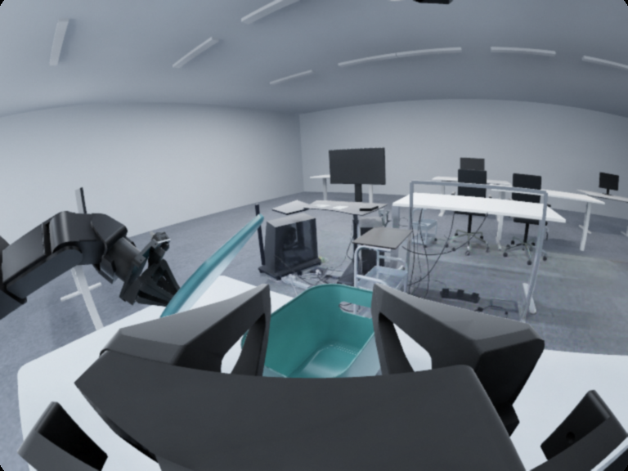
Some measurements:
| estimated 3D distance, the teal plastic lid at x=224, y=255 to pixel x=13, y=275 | 33.9 centimeters |
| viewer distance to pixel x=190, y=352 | 4.3 centimeters |
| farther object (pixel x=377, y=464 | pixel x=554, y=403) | Pixel x=554, y=403 |
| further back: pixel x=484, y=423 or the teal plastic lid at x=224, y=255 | The teal plastic lid at x=224, y=255 |
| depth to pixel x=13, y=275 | 20.2 centimeters |
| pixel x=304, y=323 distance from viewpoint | 49.9 centimeters |
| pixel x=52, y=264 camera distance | 24.8 centimeters |
